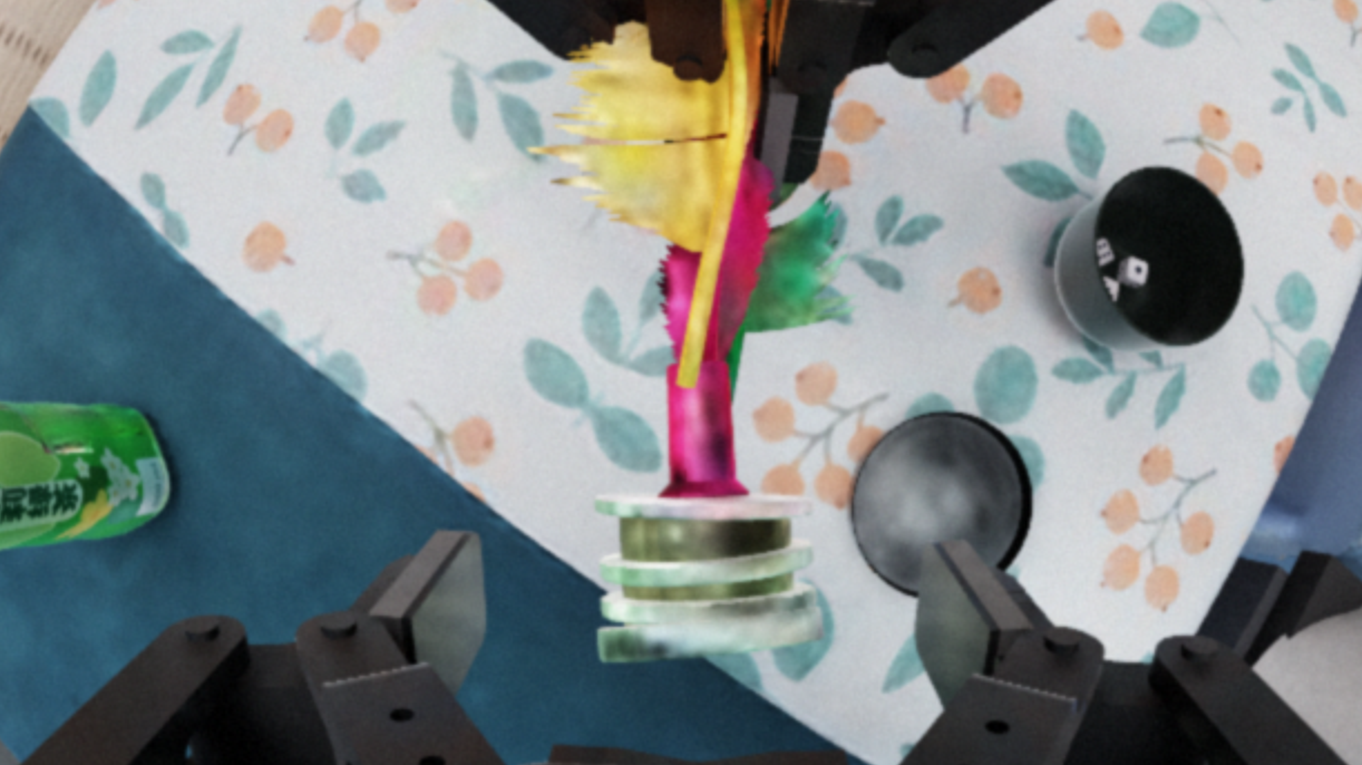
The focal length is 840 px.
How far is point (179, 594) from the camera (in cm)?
36.5
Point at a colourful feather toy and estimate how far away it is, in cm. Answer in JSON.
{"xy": [718, 284], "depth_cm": 15.1}
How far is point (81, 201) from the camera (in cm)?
38.6
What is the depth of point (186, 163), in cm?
38.7
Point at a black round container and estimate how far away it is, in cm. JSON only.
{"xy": [1195, 282], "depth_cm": 34.7}
